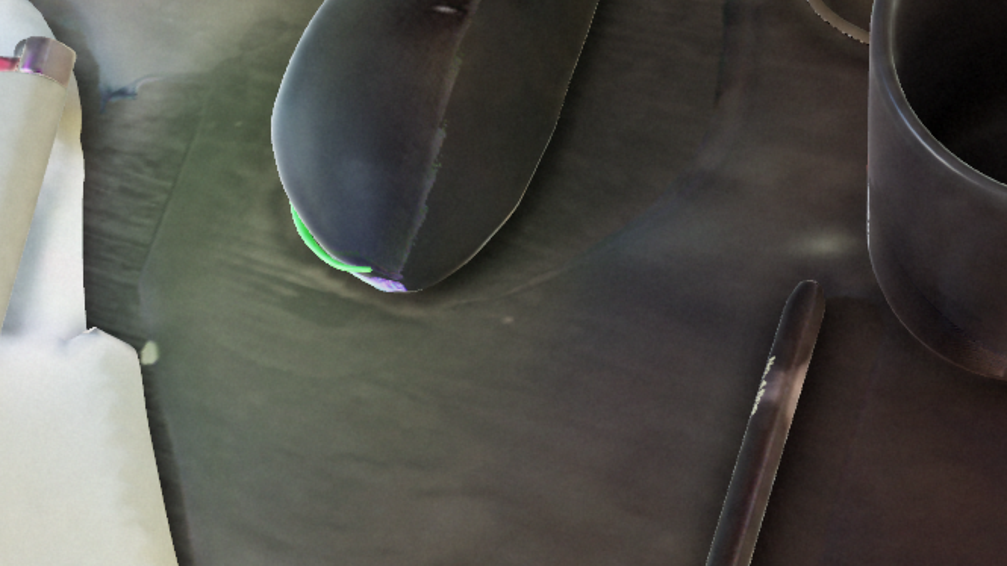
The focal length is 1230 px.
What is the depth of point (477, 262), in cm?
31.0
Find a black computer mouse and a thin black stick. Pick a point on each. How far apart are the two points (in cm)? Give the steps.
Black computer mouse: pixel (427, 71), depth ≈ 28.5 cm
Thin black stick: pixel (801, 312), depth ≈ 27.8 cm
Offset across the image ≈ 10.3 cm
Depth offset = 28.5 - 27.8 = 0.7 cm
Distance = √(offset across the image² + depth offset²) = √(10.3² + 0.7²) = 10.3 cm
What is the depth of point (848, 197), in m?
0.295
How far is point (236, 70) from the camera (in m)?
0.342
